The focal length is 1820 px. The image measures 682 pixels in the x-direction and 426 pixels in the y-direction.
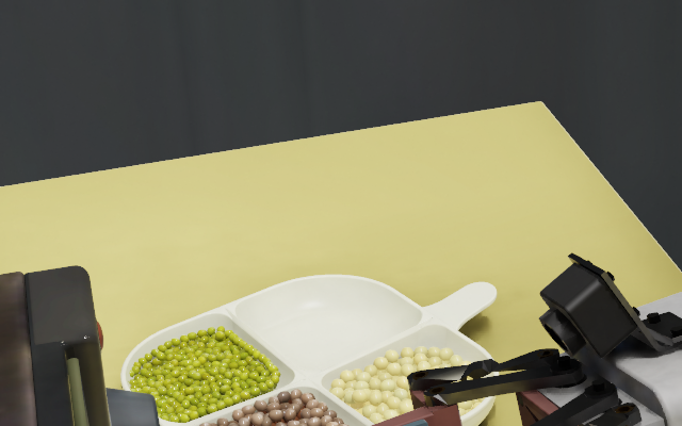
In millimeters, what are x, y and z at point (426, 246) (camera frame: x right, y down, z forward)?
(49, 19, 1047)

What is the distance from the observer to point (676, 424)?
1.891 feet

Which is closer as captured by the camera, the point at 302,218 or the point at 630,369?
the point at 630,369

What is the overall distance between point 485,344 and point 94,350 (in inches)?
15.45

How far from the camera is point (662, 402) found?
57.7 centimetres

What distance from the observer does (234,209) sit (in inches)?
43.52

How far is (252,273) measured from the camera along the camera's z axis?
40.72 inches

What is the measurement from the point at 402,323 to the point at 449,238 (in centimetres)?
10.7

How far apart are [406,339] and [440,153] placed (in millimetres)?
243

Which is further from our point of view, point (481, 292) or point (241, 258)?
point (241, 258)

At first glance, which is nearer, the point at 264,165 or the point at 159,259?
the point at 159,259

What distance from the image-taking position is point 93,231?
3.586 ft

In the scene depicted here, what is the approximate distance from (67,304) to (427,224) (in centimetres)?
48.6

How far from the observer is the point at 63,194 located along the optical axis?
44.88 inches

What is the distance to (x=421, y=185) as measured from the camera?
111.5 centimetres

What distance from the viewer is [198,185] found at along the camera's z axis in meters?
1.137

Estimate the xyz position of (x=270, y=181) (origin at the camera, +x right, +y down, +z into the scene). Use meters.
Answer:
(-0.044, -0.020, 1.135)

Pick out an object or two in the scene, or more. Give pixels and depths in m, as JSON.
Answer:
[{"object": "mung beans", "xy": [205, 362], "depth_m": 0.931}]
